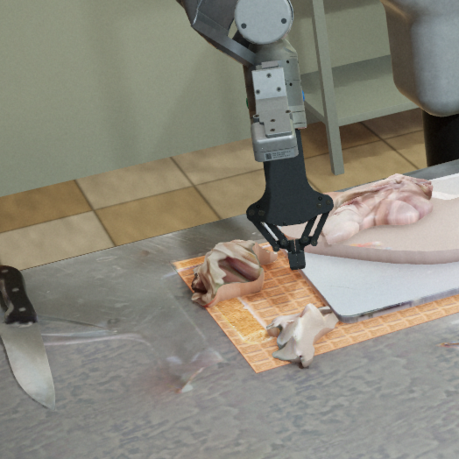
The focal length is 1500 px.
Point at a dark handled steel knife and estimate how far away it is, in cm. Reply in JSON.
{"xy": [12, 284], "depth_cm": 169.0}
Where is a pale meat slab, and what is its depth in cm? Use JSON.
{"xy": [448, 236], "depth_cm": 167.5}
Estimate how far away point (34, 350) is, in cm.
156.7
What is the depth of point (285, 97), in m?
1.486
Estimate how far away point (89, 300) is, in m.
1.682
